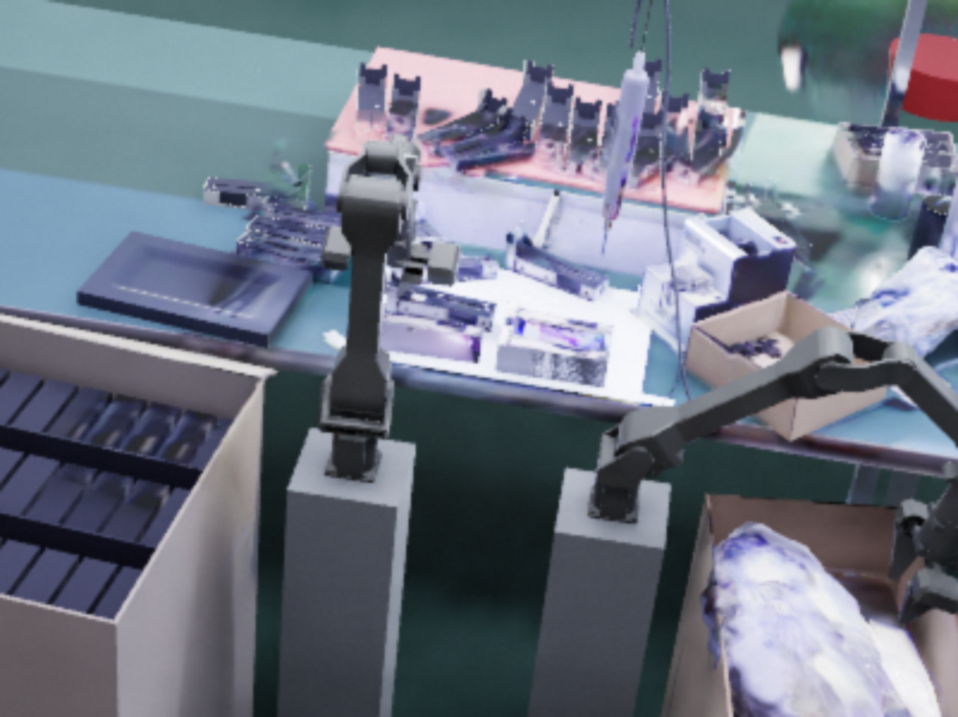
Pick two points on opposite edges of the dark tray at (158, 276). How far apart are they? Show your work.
Actual size ≈ 28.5 cm
Edge pixels: (100, 266), (293, 310)
Size in pixels = sqrt((293 - 100)^2 + (310 - 266)^2) = 198 px
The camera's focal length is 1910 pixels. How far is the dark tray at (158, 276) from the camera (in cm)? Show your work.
Distance from the camera = focal length * actual size / size in pixels = 1910 * 28.5 / 198 = 274.9 cm
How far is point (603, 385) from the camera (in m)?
2.666
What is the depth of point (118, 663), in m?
2.192
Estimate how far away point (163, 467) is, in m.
2.504
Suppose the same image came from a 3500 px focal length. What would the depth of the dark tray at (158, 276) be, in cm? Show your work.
Distance from the camera = focal length * actual size / size in pixels = 3500 * 28.5 / 198 = 503.8 cm
